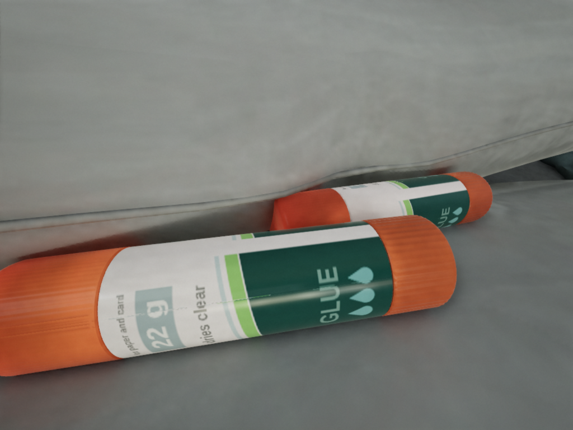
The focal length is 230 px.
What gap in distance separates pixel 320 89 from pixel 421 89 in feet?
0.158

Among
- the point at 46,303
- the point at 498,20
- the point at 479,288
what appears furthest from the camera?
the point at 498,20

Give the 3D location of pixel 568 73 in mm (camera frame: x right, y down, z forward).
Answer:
(153, -77, 125)

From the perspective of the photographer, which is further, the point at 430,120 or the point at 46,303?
the point at 430,120

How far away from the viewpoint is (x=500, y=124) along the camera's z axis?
0.118 m

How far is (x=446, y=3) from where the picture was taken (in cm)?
11.8

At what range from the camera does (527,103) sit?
12.0 centimetres

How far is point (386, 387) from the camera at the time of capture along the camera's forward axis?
0.049 m

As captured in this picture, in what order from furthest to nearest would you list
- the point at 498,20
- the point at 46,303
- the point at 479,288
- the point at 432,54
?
the point at 498,20 → the point at 432,54 → the point at 479,288 → the point at 46,303

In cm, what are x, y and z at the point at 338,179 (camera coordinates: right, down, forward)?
(2.3, -1.6, 10.2)

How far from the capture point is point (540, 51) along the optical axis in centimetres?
11.9

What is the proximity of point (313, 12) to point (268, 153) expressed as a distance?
5.1cm

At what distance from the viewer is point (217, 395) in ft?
0.152

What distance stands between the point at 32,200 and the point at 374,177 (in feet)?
0.380

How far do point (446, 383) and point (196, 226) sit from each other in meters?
0.074

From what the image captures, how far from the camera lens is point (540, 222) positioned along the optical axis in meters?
0.124

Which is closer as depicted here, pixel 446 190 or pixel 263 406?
pixel 263 406

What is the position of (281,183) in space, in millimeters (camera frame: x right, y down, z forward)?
(-2, -10, 78)

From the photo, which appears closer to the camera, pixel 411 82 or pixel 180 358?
pixel 180 358

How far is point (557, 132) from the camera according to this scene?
0.142 meters

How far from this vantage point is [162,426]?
43mm

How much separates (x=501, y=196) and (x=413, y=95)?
13.0 centimetres

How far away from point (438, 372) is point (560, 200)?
0.198m
